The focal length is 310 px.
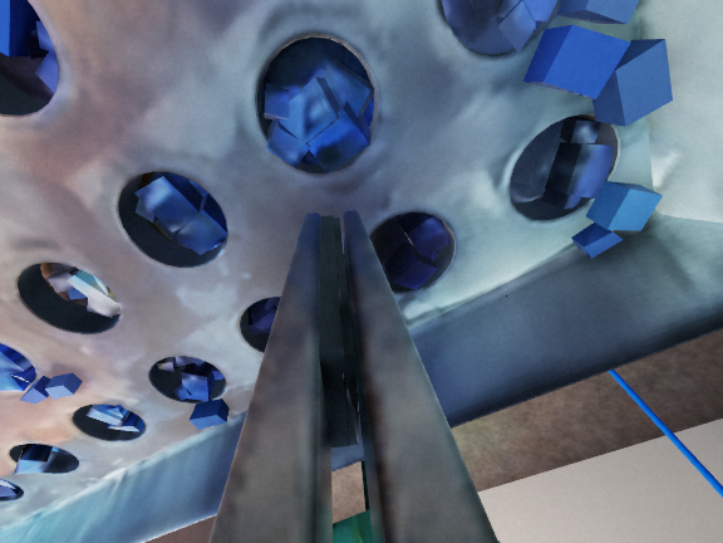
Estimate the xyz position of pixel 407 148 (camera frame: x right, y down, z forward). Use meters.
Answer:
(0.013, -0.037, 0.093)

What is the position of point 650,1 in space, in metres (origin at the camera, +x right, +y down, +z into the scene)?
(0.069, -0.065, 0.078)

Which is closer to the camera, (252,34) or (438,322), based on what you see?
(252,34)

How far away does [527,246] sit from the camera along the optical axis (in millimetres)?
117

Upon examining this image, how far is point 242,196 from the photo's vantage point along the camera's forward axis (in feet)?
0.313

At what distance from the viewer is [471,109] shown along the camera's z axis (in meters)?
0.089

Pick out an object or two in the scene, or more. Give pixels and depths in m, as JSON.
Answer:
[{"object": "small blue block", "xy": [564, 67], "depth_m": 0.077}, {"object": "blue pipe", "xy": [672, 435], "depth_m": 1.153}]

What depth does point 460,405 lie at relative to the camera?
0.337ft

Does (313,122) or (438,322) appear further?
(438,322)

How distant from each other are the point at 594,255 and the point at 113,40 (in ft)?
0.514

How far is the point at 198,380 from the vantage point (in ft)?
0.469

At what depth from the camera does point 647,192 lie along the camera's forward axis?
0.098 meters

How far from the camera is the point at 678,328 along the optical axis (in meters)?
0.088

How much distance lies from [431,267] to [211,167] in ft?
0.265

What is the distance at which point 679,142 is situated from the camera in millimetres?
94

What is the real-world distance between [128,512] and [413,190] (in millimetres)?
208

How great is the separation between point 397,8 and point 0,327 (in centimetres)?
17.7

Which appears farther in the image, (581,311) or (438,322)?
(438,322)
